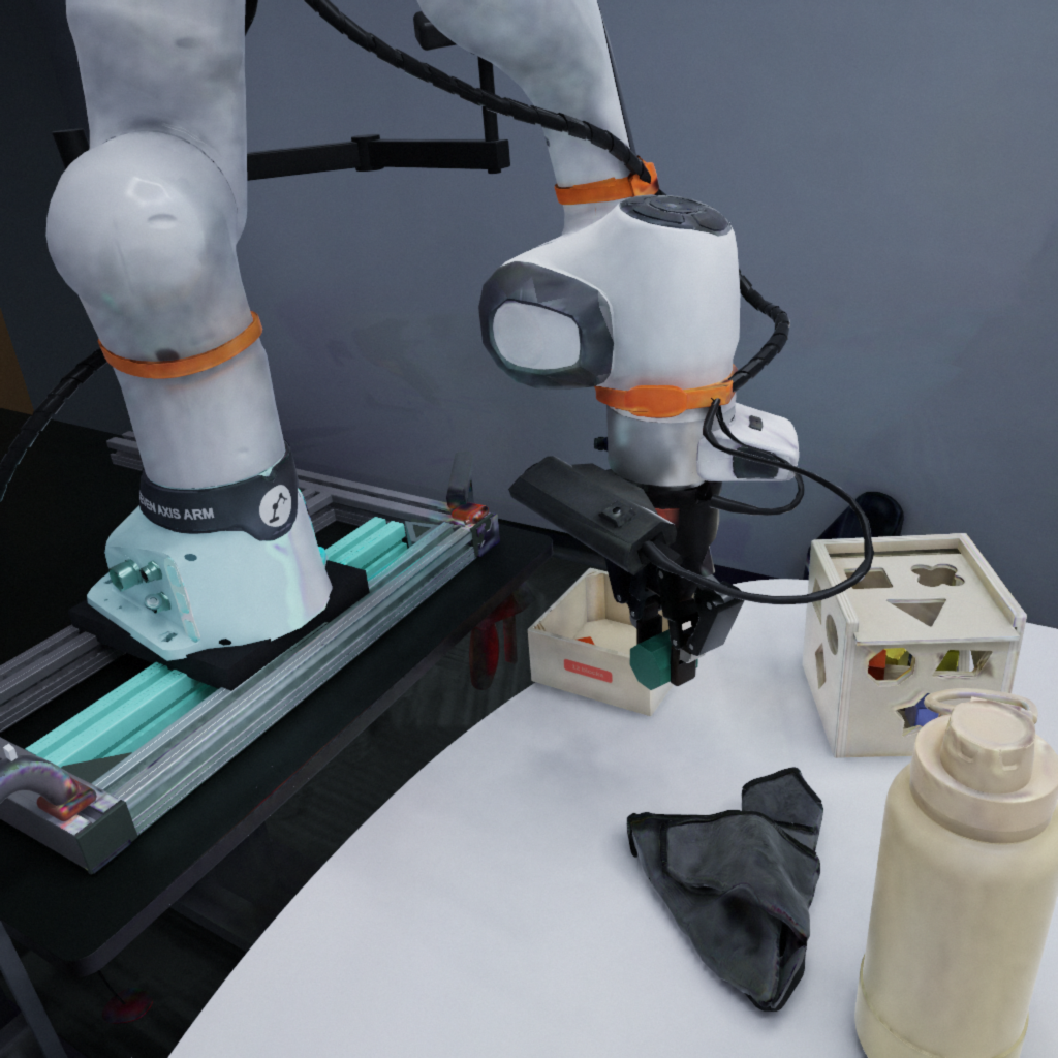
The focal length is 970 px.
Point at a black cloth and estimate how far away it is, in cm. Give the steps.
Pixel: (730, 912)
Endpoints: (722, 812), (780, 1009)
Span in the image = √((780 − 722)² + (1009 − 812)²) = 205 px
True span ≈ 14.1 cm
Distance = focal length × true span / span in the image = 970 × 14.1 / 205 = 66.7 cm
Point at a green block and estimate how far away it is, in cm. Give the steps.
Pixel: (656, 651)
Endpoints: (645, 639), (666, 682)
Span in the image = √((666 − 645)² + (682 − 639)²) = 48 px
True span ≈ 3.7 cm
Distance = focal length × true span / span in the image = 970 × 3.7 / 48 = 74.8 cm
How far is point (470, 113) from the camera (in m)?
2.251
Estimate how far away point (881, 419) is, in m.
2.066
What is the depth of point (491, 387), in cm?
257.4
